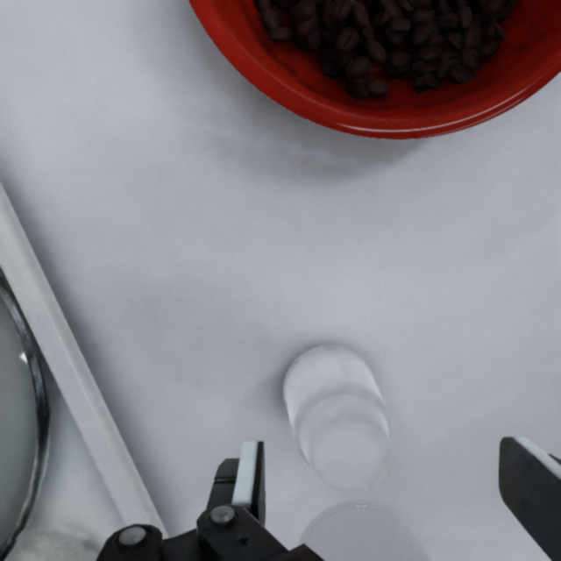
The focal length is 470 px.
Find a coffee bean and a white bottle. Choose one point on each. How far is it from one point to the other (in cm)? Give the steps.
Coffee bean: pixel (306, 12), depth: about 18.9 cm
White bottle: pixel (328, 415), depth: about 17.0 cm
Offset across the image: about 15.7 cm
Depth offset = 18.9 - 17.0 = 1.9 cm
Distance = sqrt(offset across the image^2 + depth offset^2) = sqrt(15.7^2 + 1.9^2) = 15.8 cm
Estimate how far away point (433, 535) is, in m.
0.246
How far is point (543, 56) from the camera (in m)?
0.170
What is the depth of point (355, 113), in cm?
18.0
